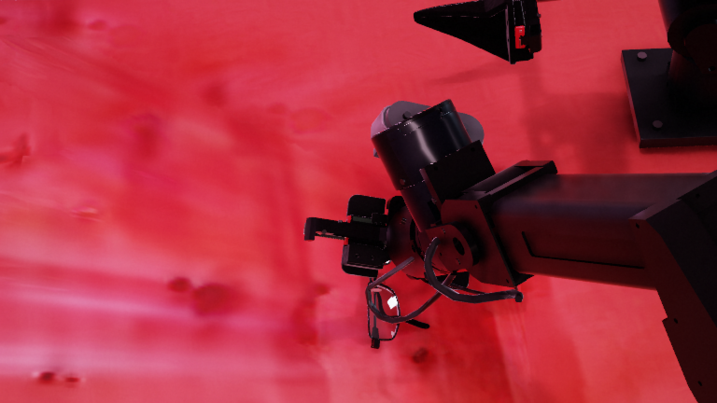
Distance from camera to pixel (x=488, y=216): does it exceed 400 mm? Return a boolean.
True
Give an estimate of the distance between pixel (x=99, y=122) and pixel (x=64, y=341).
233 mm.
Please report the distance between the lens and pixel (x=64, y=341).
1086 mm.
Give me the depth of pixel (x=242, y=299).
1107 mm.
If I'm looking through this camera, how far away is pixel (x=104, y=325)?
1095 mm.
